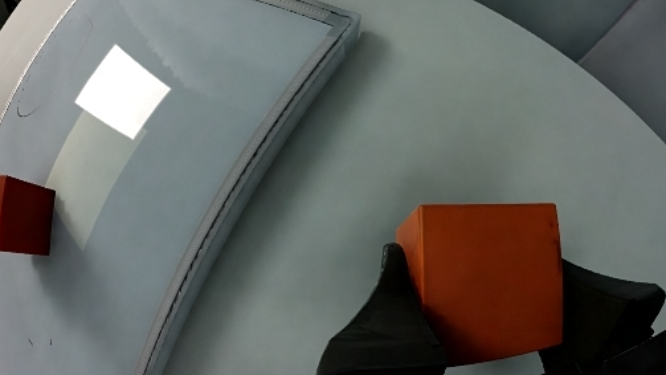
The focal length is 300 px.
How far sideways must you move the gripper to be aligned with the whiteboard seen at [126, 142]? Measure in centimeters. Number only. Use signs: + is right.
-19.0
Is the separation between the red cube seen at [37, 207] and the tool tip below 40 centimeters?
yep
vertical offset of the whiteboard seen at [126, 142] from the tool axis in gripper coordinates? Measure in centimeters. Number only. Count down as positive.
-4.7
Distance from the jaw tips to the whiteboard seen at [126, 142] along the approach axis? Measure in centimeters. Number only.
5.1
